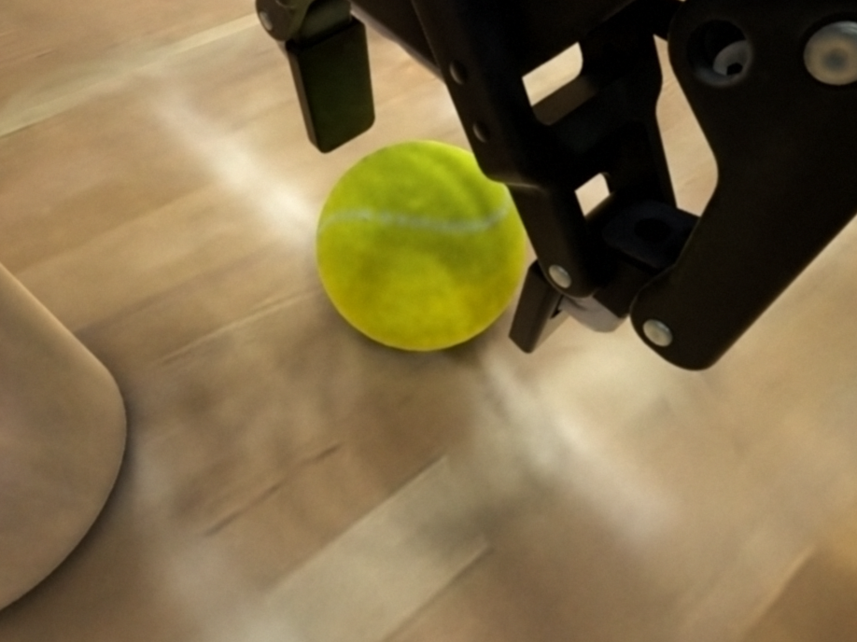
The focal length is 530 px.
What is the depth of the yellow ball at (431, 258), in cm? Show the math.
Actual size ≈ 5.8 cm
Opposite edges: (345, 172), (493, 320)
Size in pixels = √((493 - 345)² + (320 - 172)²) = 209 px
Depth = focal length × actual size / size in pixels = 530 × 5.8 / 209 = 14.7 cm
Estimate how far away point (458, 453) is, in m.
0.158
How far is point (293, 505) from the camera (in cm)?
15.0
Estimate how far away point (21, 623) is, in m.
0.134
